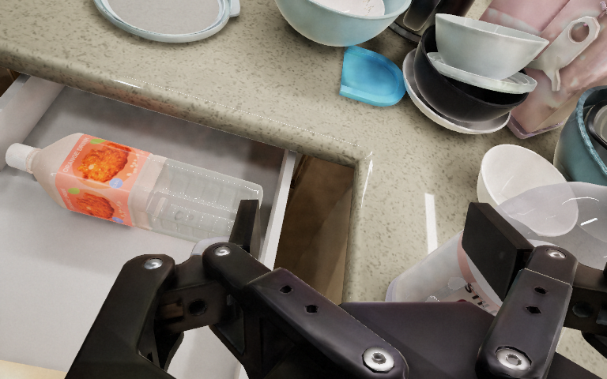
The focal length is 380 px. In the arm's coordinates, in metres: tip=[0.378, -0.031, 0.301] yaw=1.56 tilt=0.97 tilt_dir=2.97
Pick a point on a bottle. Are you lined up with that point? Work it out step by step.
Bottle: pixel (142, 198)
Where the gripper would land if it went straight down: (257, 335)
Offset right in the image ≈ -0.144 m
Offset up in the image ≈ 0.140 m
Image right, in the arm's axes = (cos(yaw), sin(yaw)) = (cos(1.56), sin(1.56)) = (0.011, 1.000)
Image up, in the arm's axes = (-sin(yaw), cos(yaw)) = (-1.000, 0.011)
Move = offset right × image right + offset up × image up = -0.144 × (0.011, 1.000) + 0.140 × (-1.000, 0.011) = (-0.142, -0.142) m
Goal = tip + move = (0.378, -0.031) + (-0.142, -0.142) = (0.236, -0.173) m
Length of the move = √((-0.142)² + (-0.142)²) = 0.201 m
Lined up (within 0.02 m)? 0.201 ≥ 0.02, so no
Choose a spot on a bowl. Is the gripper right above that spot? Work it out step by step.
Bowl: pixel (463, 34)
Where the gripper would land if it went straight down: (257, 335)
Offset right in the image ≈ 0.212 m
Offset up in the image ≈ 0.336 m
Image right, in the arm's axes = (cos(yaw), sin(yaw)) = (cos(1.56), sin(1.56)) = (0.011, 1.000)
Image up, in the arm's axes = (-sin(yaw), cos(yaw)) = (-1.000, 0.011)
Move = offset right × image right + offset up × image up = 0.212 × (0.011, 1.000) + 0.336 × (-1.000, 0.011) = (-0.334, 0.216) m
Goal = tip + move = (0.378, -0.031) + (-0.334, 0.216) = (0.044, 0.185) m
Length of the move = √((-0.334)² + 0.216²) = 0.398 m
Lined up (within 0.02 m)? 0.398 ≥ 0.02, so no
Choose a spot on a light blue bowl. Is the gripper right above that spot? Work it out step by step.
Light blue bowl: pixel (311, 23)
Where the gripper would land if it went straight down: (257, 335)
Offset right in the image ≈ 0.032 m
Offset up in the image ≈ 0.378 m
Image right, in the arm's axes = (cos(yaw), sin(yaw)) = (cos(1.56), sin(1.56)) = (0.011, 1.000)
Image up, in the arm's axes = (-sin(yaw), cos(yaw)) = (-1.000, 0.011)
Move = offset right × image right + offset up × image up = 0.032 × (0.011, 1.000) + 0.378 × (-1.000, 0.011) = (-0.378, 0.036) m
Goal = tip + move = (0.378, -0.031) + (-0.378, 0.036) = (0.000, 0.005) m
Length of the move = √((-0.378)² + 0.036²) = 0.380 m
Lined up (within 0.02 m)? 0.380 ≥ 0.02, so no
